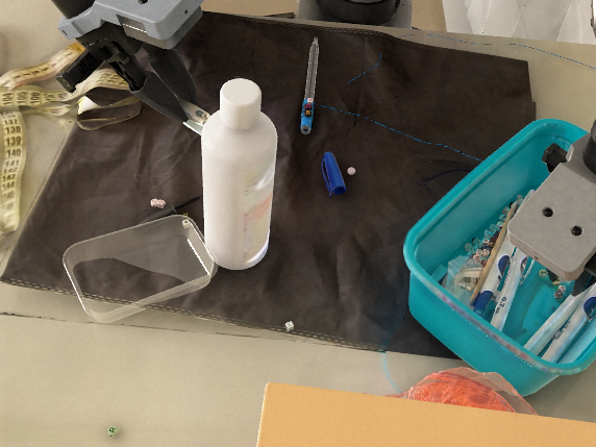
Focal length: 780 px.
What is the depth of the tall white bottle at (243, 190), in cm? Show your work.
Physical span ≈ 4.7 cm
Edge pixels: (203, 190), (272, 190)
Span in pixels = 272 - 203 = 69 px
Distance = focal length × physical span / span in pixels = 780 × 4.7 / 69 = 53.1 cm
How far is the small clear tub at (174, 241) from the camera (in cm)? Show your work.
Physical span ≈ 9.8 cm
Edge pixels: (75, 290), (205, 240)
Span in pixels = √((205 - 75)² + (290 - 240)²) = 139 px
Distance = focal length × physical span / span in pixels = 780 × 9.8 / 139 = 55.0 cm
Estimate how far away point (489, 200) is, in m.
0.623
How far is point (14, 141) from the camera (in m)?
0.633
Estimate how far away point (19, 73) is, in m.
0.677
